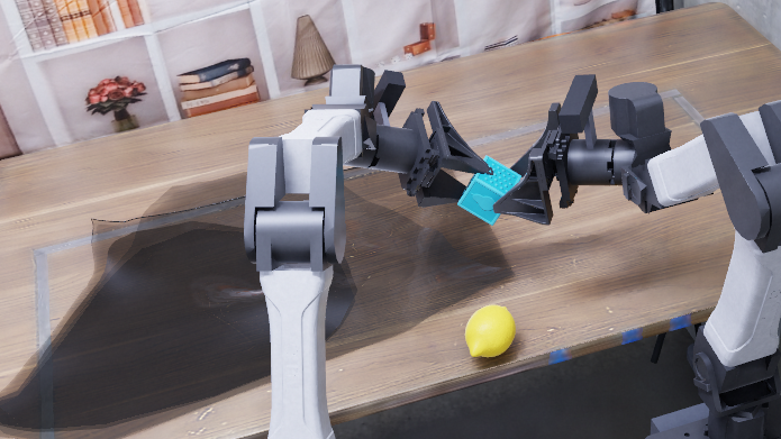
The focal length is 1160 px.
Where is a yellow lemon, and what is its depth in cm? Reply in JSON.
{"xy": [497, 330], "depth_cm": 143.9}
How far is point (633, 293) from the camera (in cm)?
154.9
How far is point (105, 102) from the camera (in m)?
1.90
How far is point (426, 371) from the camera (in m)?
1.46
